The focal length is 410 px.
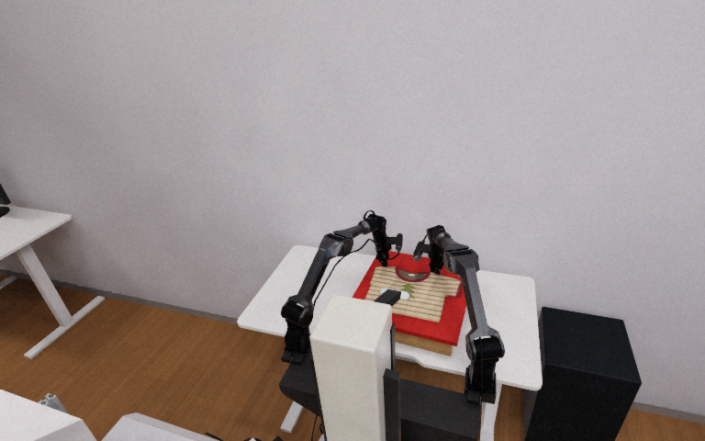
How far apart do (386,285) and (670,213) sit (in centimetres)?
111.6

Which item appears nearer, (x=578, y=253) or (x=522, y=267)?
(x=578, y=253)

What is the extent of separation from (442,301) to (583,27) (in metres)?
1.06

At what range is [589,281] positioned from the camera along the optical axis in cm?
178.2

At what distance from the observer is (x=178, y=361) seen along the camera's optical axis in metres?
2.52

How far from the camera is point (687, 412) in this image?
1.97 m

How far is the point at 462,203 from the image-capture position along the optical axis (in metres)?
1.78

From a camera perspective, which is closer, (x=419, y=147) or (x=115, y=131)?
(x=419, y=147)

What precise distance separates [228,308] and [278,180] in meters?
1.14

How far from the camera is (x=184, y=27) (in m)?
1.76

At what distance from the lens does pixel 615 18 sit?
128.6cm

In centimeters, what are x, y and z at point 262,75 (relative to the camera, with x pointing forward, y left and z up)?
(176.7, 39.0, 63.0)

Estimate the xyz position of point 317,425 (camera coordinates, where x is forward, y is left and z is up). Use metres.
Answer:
(2.098, 0.183, -1.062)

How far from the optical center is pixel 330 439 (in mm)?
1082

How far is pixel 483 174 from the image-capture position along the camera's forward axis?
1683 mm

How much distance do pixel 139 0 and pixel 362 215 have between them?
4.492ft

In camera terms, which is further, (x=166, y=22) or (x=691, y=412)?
(x=691, y=412)
